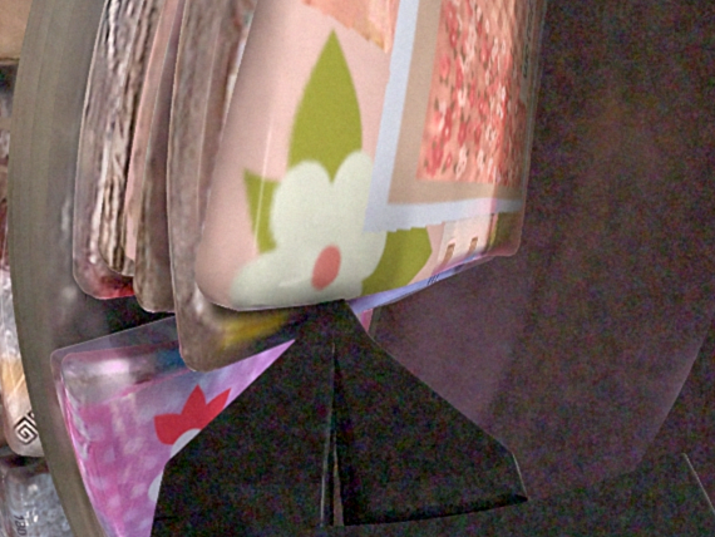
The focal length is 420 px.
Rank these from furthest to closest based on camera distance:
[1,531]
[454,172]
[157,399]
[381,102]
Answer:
1. [1,531]
2. [157,399]
3. [454,172]
4. [381,102]

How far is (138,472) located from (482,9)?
25.7 cm

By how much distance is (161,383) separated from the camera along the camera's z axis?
0.169m

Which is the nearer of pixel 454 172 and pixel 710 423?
pixel 454 172

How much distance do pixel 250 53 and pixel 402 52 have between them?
42mm

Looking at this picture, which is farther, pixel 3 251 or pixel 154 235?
pixel 3 251

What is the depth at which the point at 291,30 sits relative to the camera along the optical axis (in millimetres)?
64

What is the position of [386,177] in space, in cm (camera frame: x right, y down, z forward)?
(0.7, -2.2, 10.0)

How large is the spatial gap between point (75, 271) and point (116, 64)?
84 millimetres

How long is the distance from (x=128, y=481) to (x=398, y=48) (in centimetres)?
21.3

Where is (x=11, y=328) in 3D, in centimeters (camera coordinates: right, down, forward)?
(-29.7, 5.8, 27.0)

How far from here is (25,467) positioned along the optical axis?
0.286 m

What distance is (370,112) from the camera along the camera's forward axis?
0.087 meters

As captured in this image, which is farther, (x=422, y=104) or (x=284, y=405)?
(x=422, y=104)

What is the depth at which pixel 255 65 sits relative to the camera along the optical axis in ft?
0.214

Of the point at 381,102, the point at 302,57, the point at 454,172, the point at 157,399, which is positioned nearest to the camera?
the point at 302,57

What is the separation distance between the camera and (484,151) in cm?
17.2

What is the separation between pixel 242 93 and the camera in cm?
6.7

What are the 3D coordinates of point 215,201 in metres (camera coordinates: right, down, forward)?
(-0.026, -0.012, 0.073)

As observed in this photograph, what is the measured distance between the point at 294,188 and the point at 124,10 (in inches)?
4.31

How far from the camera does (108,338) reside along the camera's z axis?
0.166 metres

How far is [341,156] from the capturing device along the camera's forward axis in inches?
3.28

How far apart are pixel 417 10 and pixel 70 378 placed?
0.172 metres
